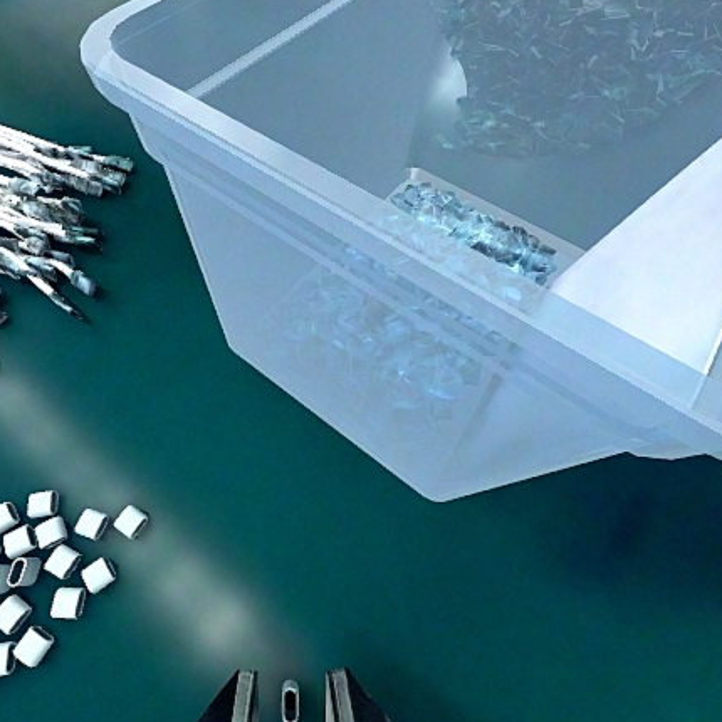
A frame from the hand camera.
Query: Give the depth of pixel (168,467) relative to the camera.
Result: 0.148 metres.
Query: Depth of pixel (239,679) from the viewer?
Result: 0.086 metres.
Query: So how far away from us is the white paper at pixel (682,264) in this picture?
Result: 0.124 metres.
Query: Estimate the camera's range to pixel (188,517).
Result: 0.139 metres.
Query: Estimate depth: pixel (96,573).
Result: 0.115 metres.
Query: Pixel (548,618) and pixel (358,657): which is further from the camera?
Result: Pixel (548,618).
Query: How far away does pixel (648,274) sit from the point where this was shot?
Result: 0.136 metres.
